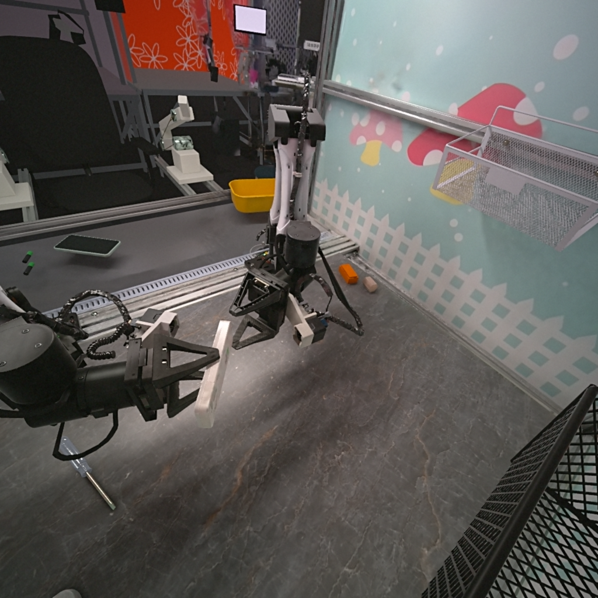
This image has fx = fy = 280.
In this photo, does the black wire basket @ <492, 522> lie less than 20 cm from the point the shot was taken from? Write 1 for yes and 0 for no.
Answer:
1
How much farther from the viewer is the phone @ <97, 249> than pixel <44, 457>, in centimeters?
Answer:
That's about 36.1 cm.
From the camera's viewpoint, is the white wire basket @ <503, 180> closer in than the white remote control @ <218, 371>? Write 1 for yes and 0 for no.
Answer:
0
